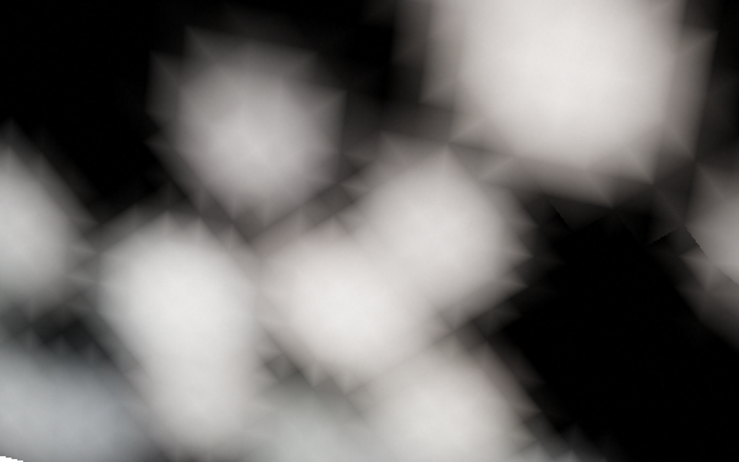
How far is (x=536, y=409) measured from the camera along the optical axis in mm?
1975

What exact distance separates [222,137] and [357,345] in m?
0.188

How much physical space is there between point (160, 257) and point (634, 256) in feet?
1.172

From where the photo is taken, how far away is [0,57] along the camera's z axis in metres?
1.954

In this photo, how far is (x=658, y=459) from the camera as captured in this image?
77.49 inches

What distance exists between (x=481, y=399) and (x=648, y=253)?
0.180 metres

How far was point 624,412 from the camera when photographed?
1958 millimetres

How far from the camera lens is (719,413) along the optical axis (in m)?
1.939

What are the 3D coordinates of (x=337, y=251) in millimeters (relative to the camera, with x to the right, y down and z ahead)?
(-24, 15, 1957)

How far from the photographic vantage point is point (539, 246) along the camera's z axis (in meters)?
1.916

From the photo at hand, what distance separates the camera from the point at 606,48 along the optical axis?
1837 millimetres

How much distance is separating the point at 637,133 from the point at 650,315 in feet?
0.467

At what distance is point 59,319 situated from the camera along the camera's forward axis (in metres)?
2.041

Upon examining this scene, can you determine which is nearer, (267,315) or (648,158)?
(648,158)

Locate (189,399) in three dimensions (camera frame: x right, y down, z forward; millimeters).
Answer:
(-138, 129, 2044)

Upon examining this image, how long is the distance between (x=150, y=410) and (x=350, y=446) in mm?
158

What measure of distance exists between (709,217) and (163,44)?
0.408 metres

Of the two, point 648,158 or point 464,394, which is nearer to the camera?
point 648,158

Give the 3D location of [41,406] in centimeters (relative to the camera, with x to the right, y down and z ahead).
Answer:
(-25.6, 13.7, 208.0)

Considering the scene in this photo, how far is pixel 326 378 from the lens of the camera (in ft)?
6.584
